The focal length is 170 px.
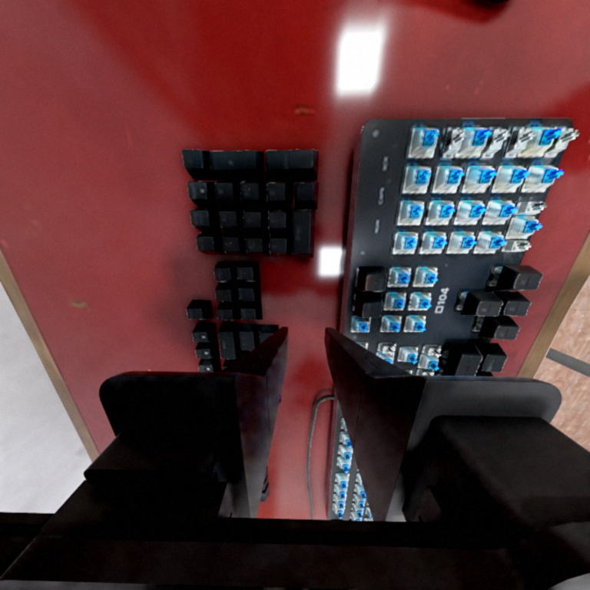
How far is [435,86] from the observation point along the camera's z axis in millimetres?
107

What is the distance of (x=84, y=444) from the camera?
234 mm

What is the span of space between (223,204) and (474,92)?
0.18 metres

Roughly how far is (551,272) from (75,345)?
0.45 metres

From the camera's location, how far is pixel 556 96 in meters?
0.11

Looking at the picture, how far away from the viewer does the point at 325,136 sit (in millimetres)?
118

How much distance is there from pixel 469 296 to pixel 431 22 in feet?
0.55

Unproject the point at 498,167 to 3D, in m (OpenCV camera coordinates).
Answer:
(0.126, -0.079, 0.106)

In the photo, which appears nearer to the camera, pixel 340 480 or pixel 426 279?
pixel 426 279

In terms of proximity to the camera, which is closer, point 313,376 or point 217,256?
point 217,256

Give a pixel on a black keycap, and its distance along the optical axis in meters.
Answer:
(201, 306), 0.152 meters

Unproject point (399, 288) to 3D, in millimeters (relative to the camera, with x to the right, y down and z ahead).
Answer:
(79, -5, 130)

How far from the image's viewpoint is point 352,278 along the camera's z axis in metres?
0.13

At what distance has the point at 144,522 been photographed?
0.095 ft

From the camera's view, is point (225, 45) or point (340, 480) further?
point (340, 480)

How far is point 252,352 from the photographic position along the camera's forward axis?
70 millimetres

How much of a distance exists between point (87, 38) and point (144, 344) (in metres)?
0.23

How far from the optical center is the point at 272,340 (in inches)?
3.26
